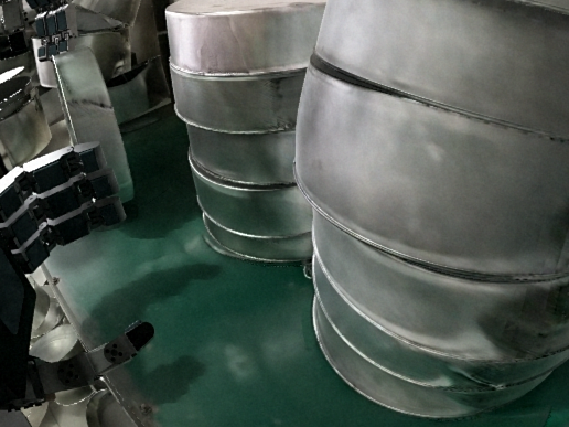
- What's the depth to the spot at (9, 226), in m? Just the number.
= 0.337
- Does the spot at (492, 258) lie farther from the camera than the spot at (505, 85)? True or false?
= true
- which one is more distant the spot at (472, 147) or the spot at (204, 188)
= spot at (204, 188)
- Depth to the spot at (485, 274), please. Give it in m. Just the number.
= 0.188
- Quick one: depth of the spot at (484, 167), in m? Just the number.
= 0.167
